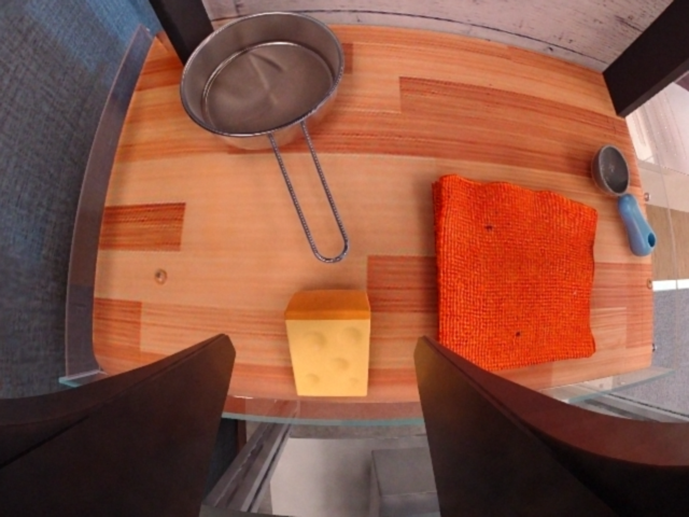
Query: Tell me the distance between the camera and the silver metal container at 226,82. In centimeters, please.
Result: 19.7
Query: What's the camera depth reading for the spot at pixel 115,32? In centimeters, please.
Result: 22.2
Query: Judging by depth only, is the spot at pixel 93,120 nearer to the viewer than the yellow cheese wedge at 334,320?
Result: no
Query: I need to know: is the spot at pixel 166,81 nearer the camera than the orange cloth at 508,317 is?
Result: no
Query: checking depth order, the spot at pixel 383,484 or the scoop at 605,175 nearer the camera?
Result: scoop at 605,175
